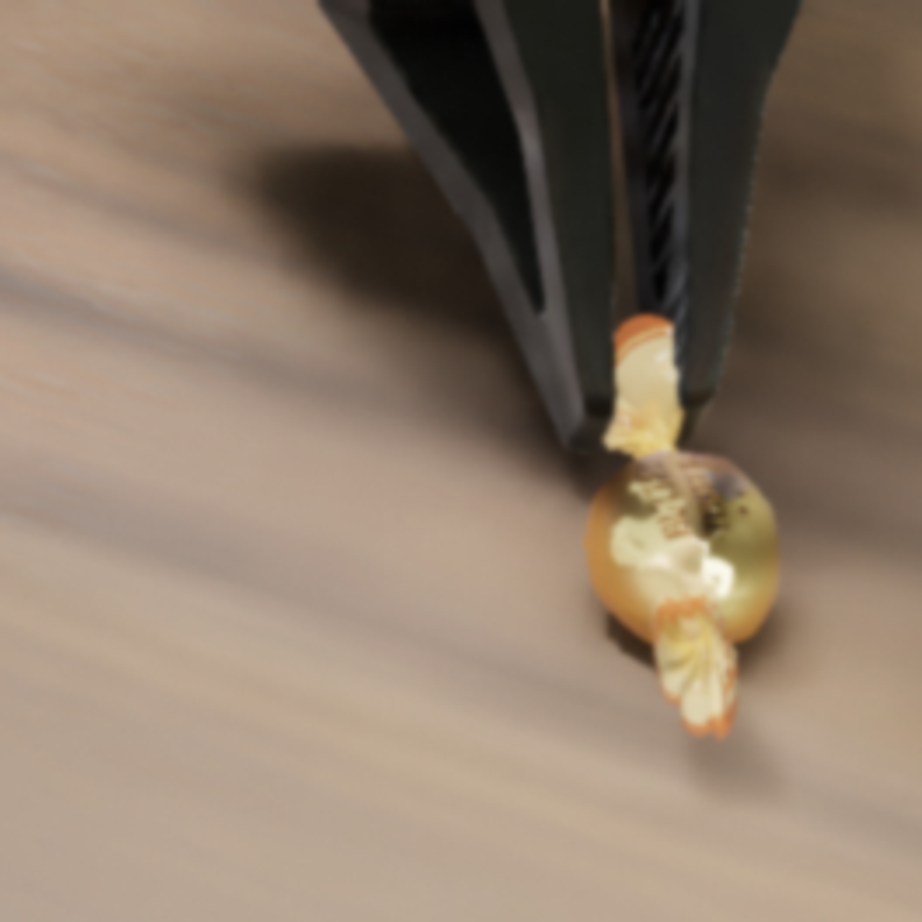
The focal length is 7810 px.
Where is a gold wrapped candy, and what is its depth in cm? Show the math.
Pixel: (717, 584)
Edges: (590, 574), (753, 487)
Size in pixels = √((753 - 590)² + (574 - 487)²) = 185 px
Real size ≈ 2.0 cm
Depth = focal length × real size / size in pixels = 7810 × 2.0 / 185 = 84.4 cm
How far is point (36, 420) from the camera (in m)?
0.866
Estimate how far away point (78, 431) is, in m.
0.865
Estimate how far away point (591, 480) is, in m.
0.869
